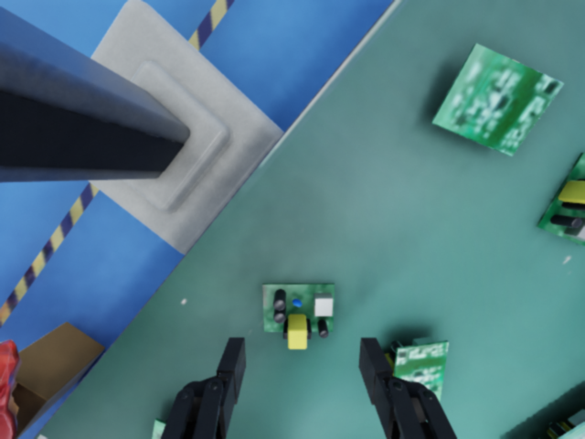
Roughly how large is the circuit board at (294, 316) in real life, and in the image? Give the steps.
Physical size ~ 4.8 cm
Opposite edges: (263, 316), (333, 316)
Size in pixels = 333 - 263 = 70 px
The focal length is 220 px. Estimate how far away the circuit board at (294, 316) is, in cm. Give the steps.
Distance = focal length * physical size / size in pixels = 220 * 4.8 / 70 = 15.1 cm
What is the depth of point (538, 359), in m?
0.16
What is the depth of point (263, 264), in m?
0.14
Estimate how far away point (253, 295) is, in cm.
14.8
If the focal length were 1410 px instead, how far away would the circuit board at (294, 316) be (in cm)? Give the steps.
Distance = focal length * physical size / size in pixels = 1410 * 4.8 / 70 = 96.7 cm
